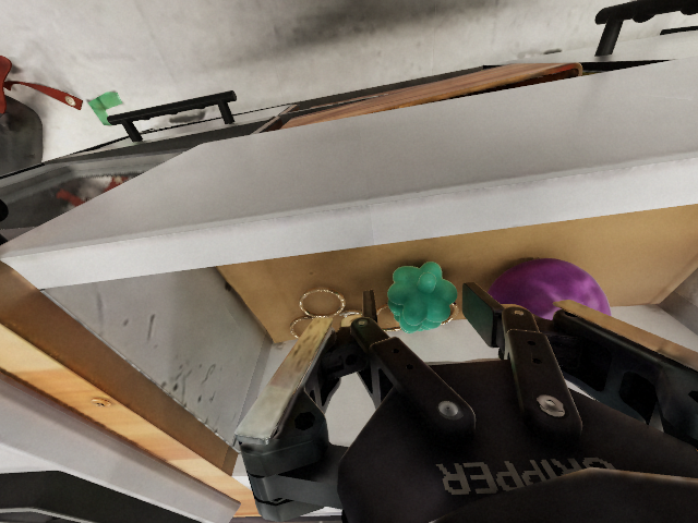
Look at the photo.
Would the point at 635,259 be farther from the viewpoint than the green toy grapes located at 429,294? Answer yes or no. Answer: Yes.
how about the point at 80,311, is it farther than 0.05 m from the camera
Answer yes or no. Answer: Yes.
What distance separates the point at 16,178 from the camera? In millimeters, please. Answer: 314 mm.
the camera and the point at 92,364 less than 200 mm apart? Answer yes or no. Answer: Yes.
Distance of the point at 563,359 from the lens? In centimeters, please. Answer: 10.7 cm.
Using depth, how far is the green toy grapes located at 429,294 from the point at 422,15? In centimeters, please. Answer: 55.0 cm.
